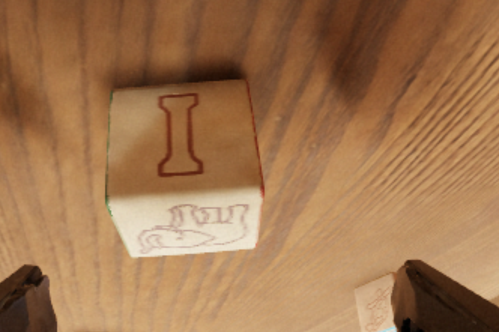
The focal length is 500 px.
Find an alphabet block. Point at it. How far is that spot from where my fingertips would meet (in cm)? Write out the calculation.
Where the fingertips would meet: pixel (220, 292), depth ≈ 9.6 cm
Alphabet block: pixel (179, 159), depth ≈ 9.7 cm
Ahead = object depth − fingertip depth = 9.7 − 9.6 = 0.1 cm
Right of the fingertips ≈ -0.8 cm
Down from the fingertips ≈ -2.7 cm
Straight-line distance = √(ahead² + right² + down²) = √(0.1² + (-0.8)² + (-2.7)²) = 2.8 cm
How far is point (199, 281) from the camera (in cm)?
22.9
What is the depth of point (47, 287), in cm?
9.3
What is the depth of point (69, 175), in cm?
13.8
